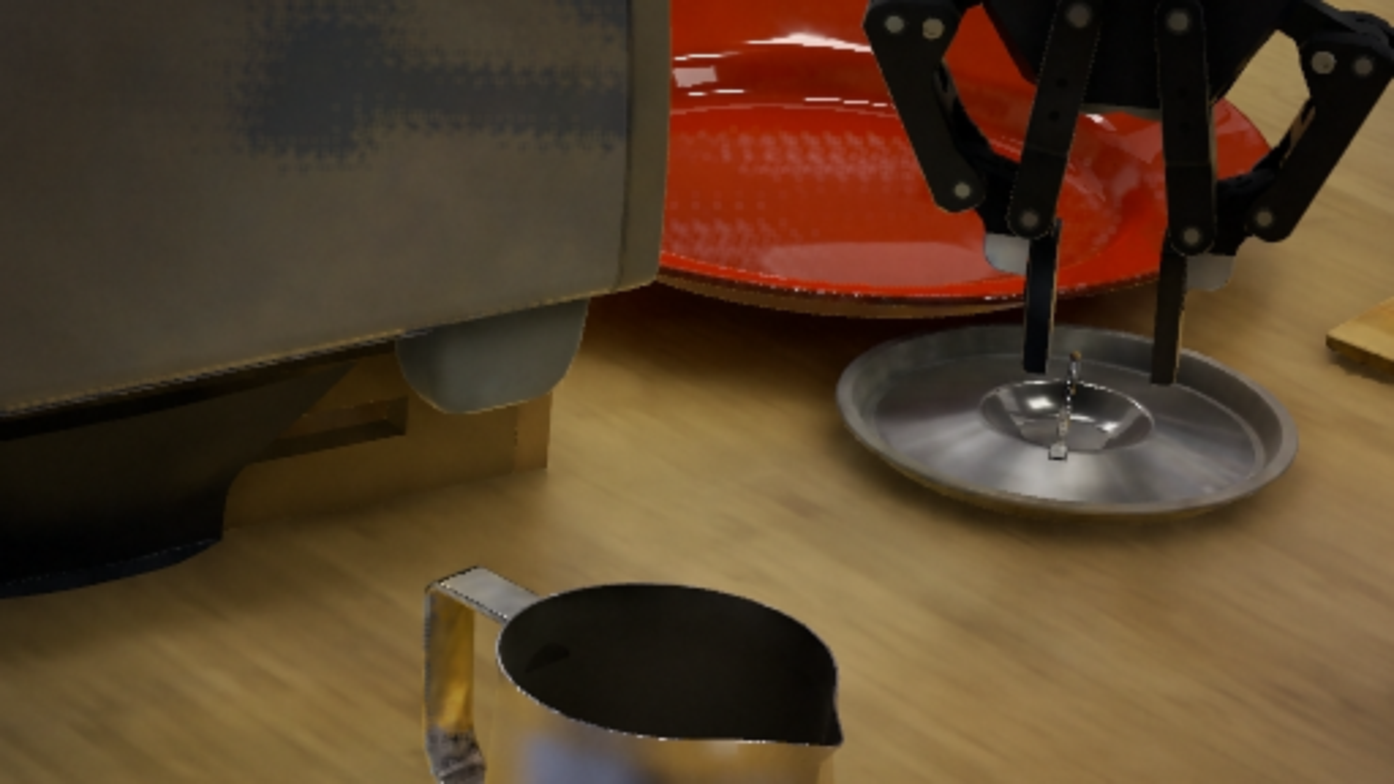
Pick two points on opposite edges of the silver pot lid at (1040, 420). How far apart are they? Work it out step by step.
Actual size ≈ 12.0 cm
Endpoints: (836, 400), (1298, 446)
Size in pixels = √((1298 - 836)² + (446 - 400)²) = 464 px
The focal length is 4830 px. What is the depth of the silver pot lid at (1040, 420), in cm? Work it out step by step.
Depth = focal length · actual size / size in pixels = 4830 · 12.0 / 464 = 124.9 cm
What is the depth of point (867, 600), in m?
1.170
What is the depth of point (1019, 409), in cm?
127.6
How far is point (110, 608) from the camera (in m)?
1.135
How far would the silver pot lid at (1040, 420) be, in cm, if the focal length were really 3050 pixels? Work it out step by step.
Depth = focal length · actual size / size in pixels = 3050 · 12.0 / 464 = 78.9 cm
